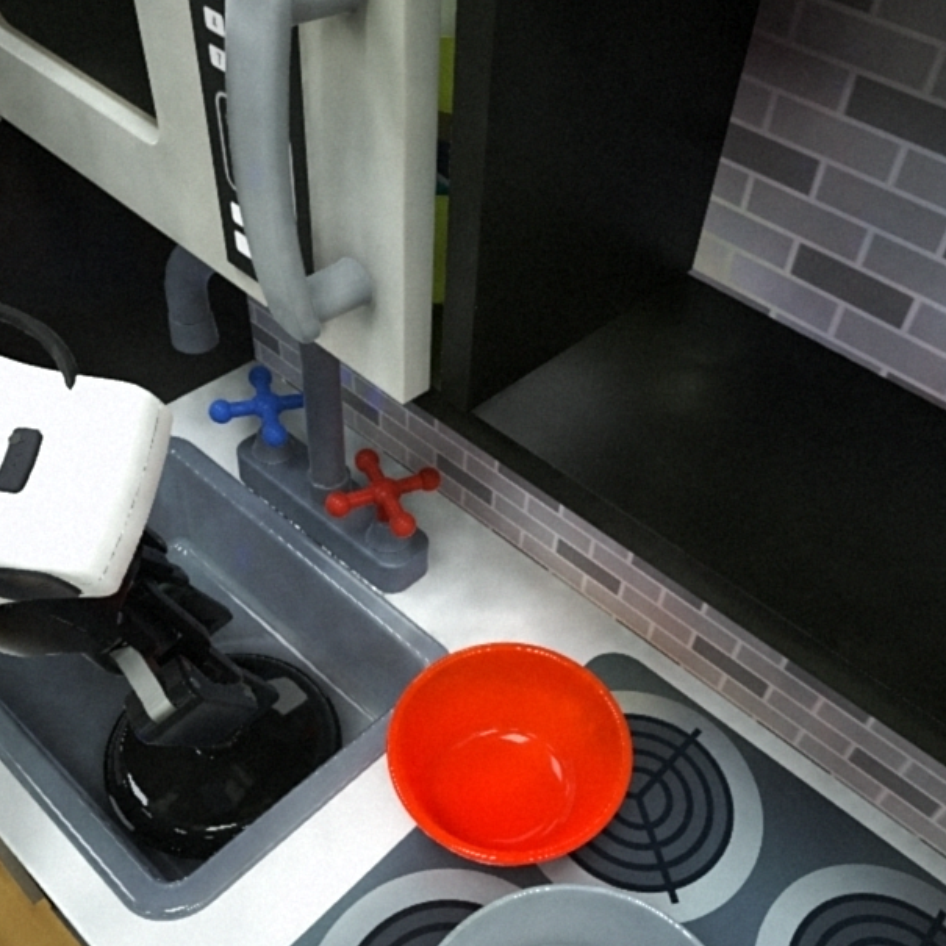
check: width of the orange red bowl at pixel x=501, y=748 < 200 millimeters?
yes
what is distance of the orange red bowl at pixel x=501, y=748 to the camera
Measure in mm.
Close to 451 millimeters.
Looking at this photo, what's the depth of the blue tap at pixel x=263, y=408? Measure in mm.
Approximately 510 millimeters.
